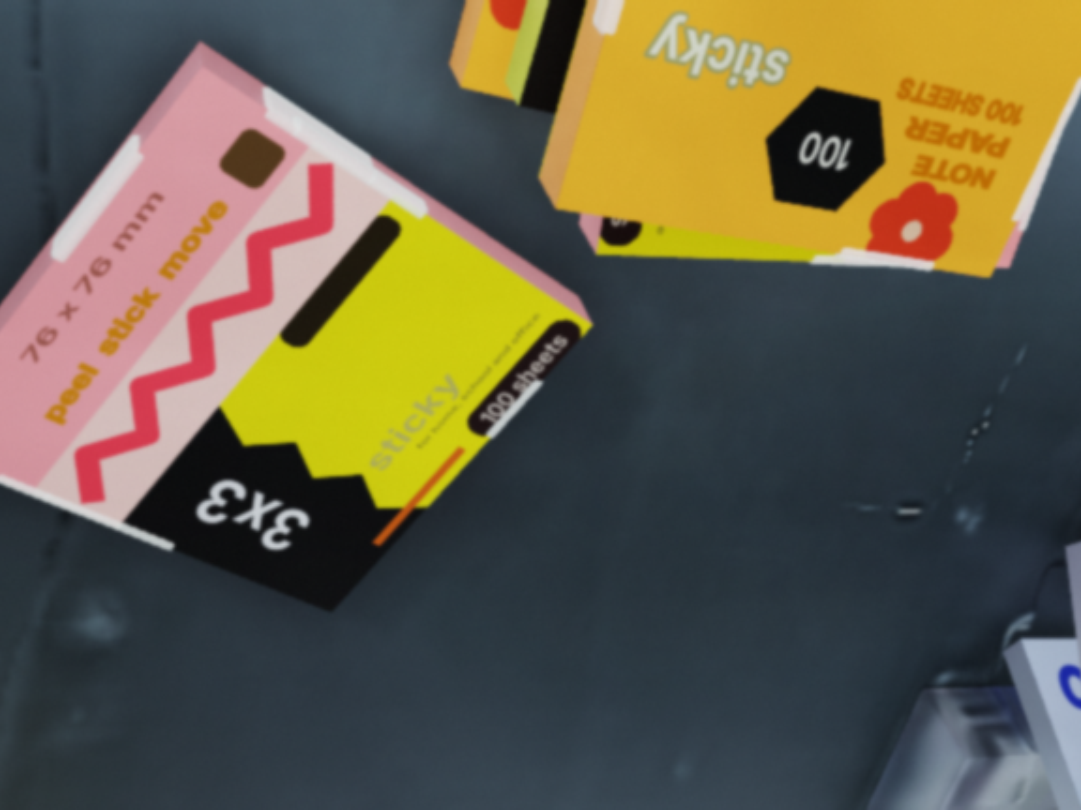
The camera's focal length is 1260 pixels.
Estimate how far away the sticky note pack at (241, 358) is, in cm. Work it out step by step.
True size ≈ 7.9 cm
Edges: (56, 232), (440, 493)
Size in pixels = √((440 − 56)² + (493 − 232)²) = 464 px
Depth = focal length × true size ÷ size in pixels = 1260 × 7.9 ÷ 464 = 21.5 cm
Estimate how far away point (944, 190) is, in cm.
20.0
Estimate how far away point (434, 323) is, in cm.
21.7
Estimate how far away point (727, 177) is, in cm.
18.5
